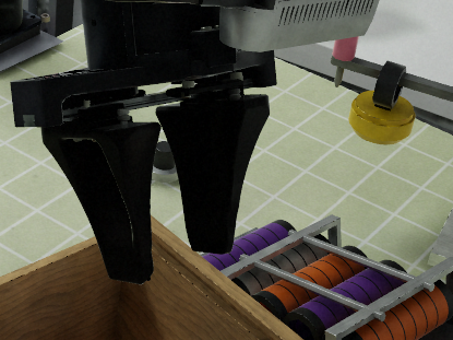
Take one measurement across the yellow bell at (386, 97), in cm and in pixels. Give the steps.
Actual size ≈ 5.8 cm
Edges: (375, 143), (395, 63)
Apparent size = √((395 - 375)² + (143 - 63)²) = 82 px
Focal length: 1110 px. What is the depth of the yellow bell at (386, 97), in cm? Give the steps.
Distance = focal length × actual size / apparent size = 1110 × 5.8 / 82 = 78.5 cm
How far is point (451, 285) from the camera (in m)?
0.661
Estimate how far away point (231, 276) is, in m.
0.670
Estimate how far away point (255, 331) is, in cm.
56.6
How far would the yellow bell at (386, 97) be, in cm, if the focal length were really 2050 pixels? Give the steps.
Distance = focal length × actual size / apparent size = 2050 × 5.8 / 82 = 145.0 cm
